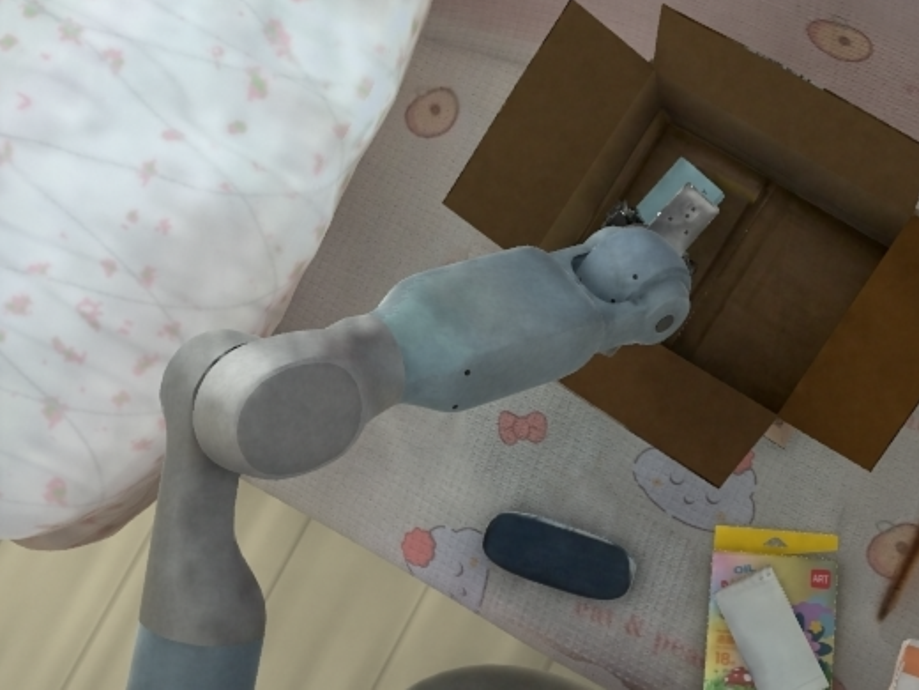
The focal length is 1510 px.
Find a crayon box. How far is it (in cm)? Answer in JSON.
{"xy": [817, 602], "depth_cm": 153.0}
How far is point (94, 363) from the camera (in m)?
1.33
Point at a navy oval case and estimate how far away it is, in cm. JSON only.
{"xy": [614, 567], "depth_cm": 155.3}
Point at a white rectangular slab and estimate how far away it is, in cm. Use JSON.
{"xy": [764, 653], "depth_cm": 152.2}
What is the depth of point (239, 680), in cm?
104.0
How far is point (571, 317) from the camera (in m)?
1.16
